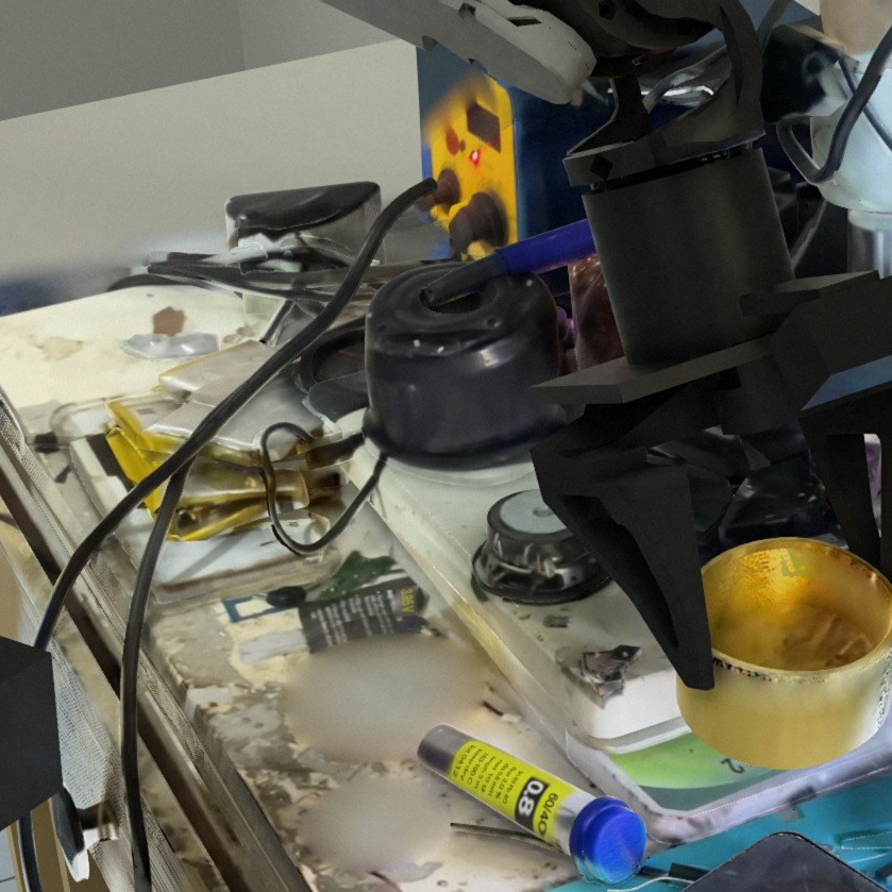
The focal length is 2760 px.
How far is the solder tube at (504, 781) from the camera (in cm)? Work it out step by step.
True size ≈ 2.0 cm
Endpoints: (490, 807), (517, 757)
Size in pixels = √((517 - 490)² + (807 - 757)²) = 57 px
Distance = focal length × true size / size in pixels = 2760 × 2.0 / 57 = 96.8 cm
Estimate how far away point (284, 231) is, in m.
1.25
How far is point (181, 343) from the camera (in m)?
1.24
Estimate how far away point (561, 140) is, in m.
1.17
